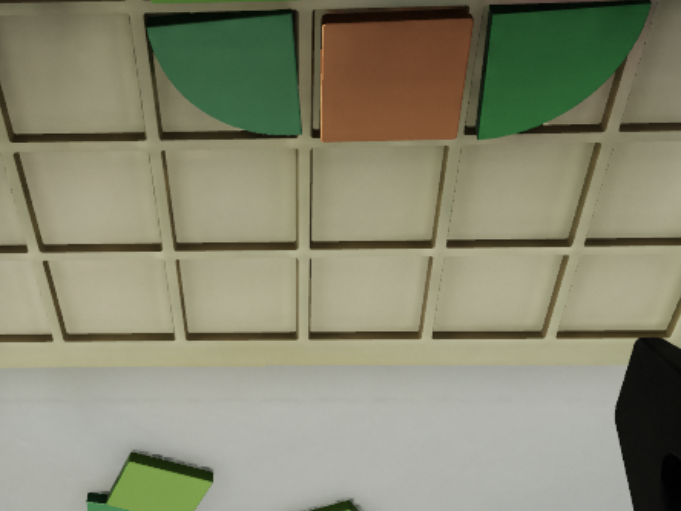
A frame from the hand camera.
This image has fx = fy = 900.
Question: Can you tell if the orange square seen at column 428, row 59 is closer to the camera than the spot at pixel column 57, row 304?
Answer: yep

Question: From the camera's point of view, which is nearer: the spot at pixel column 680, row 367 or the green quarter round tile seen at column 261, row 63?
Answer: the spot at pixel column 680, row 367

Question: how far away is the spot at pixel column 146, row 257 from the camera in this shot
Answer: 19.3 centimeters

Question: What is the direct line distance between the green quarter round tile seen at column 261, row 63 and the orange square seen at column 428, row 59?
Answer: 3.0 centimeters

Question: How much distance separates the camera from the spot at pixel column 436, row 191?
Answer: 18.9 centimeters

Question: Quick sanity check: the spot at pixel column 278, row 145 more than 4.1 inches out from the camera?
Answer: yep

